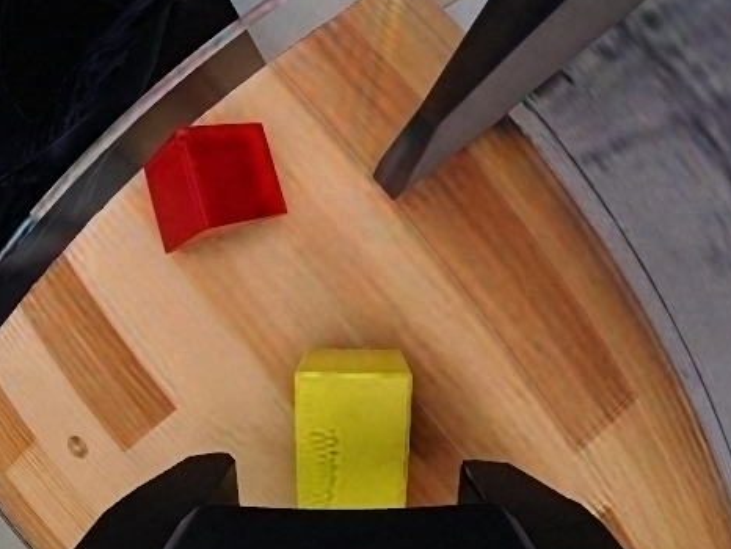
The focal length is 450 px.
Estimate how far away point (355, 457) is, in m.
0.105
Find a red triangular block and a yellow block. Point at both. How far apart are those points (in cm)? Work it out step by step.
Red triangular block: pixel (200, 174), depth ≈ 11.0 cm
Yellow block: pixel (341, 389), depth ≈ 10.4 cm
Offset in the image plane ≈ 6.4 cm
Depth offset = 11.0 - 10.4 = 0.6 cm
Distance = sqrt(offset in the image plane^2 + depth offset^2) = sqrt(6.4^2 + 0.6^2) = 6.4 cm
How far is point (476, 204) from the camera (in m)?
0.129
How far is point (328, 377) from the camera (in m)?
0.104
